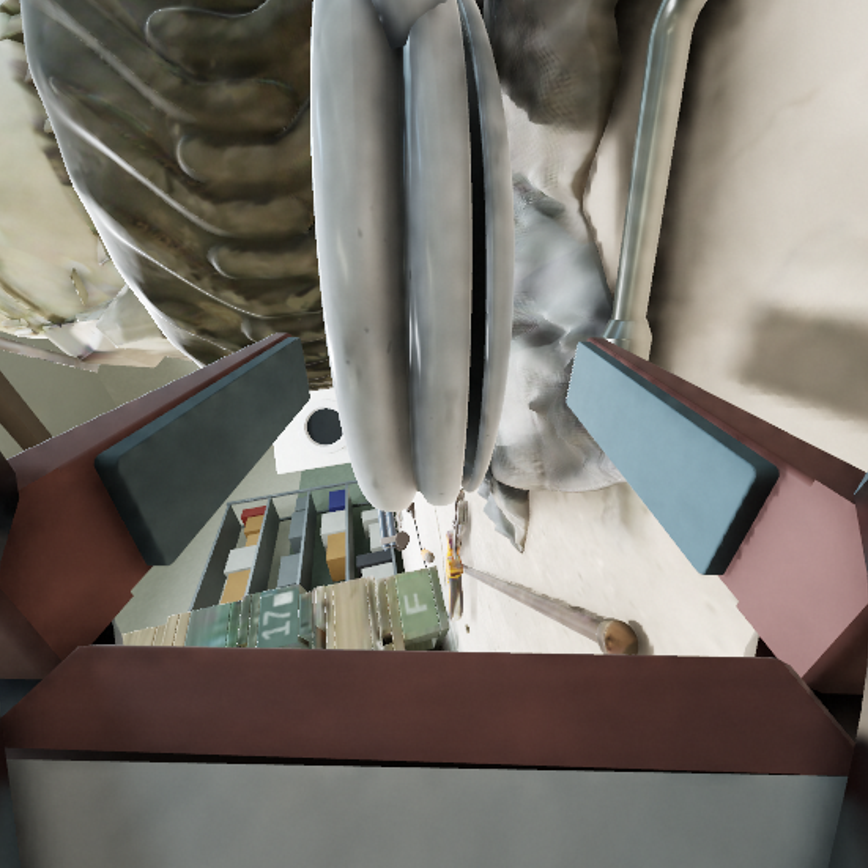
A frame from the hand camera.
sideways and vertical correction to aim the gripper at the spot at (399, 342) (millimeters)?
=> left 15 mm, up 0 mm
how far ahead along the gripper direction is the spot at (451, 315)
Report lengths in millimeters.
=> 8 mm
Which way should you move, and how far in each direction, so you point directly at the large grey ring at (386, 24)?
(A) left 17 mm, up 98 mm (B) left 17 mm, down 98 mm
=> A
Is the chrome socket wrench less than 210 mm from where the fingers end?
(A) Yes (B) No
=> A
